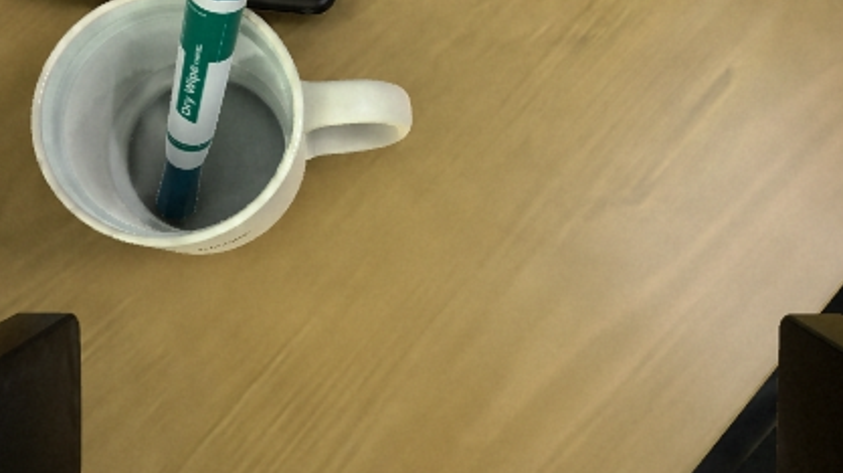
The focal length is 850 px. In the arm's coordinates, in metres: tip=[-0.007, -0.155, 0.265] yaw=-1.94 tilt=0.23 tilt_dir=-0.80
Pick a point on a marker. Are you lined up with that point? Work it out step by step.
Marker: at (189, 110)
Where the gripper would land: (358, 307)
Offset right in the picture ≈ -0.065 m
Offset up in the picture ≈ 0.073 m
Picture right, in the arm's axes = (cos(yaw), sin(yaw)) = (cos(-1.94), sin(-1.94)) = (-0.361, -0.933)
Picture up, in the arm's axes = (-sin(yaw), cos(yaw)) = (0.933, -0.361)
Move = offset right × picture right + offset up × picture up = -0.065 × (-0.361, -0.933) + 0.073 × (0.933, -0.361) = (0.092, 0.034) m
Target = tip + move = (-0.007, -0.155) + (0.092, 0.034) = (0.085, -0.121) m
Length of the move = √(0.092² + 0.034²) = 0.098 m
Lined up (within 0.02 m)? 0.098 ≥ 0.02, so no
